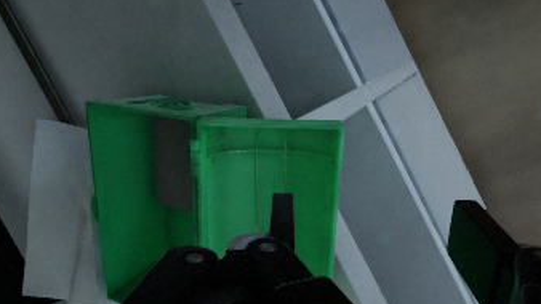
The estimated depth of the white paper at [61, 221] from the camera is 0.376 metres.
The estimated depth of the spot at pixel [384, 104] from the camera is 0.507 metres.
The estimated depth of the spot at pixel [316, 232] from the camera is 0.292 metres.
The estimated depth of the spot at pixel [508, 173] from the camera is 0.808 metres.
The estimated depth of the spot at pixel [34, 180] from the camera is 0.366 metres.
The estimated depth of the spot at pixel [437, 186] from the camera is 0.552 metres.
From the viewpoint of this photo, the spot at pixel [114, 29] is 0.333 metres away.
The range from the camera to the spot at pixel [98, 263] is 0.313 metres.
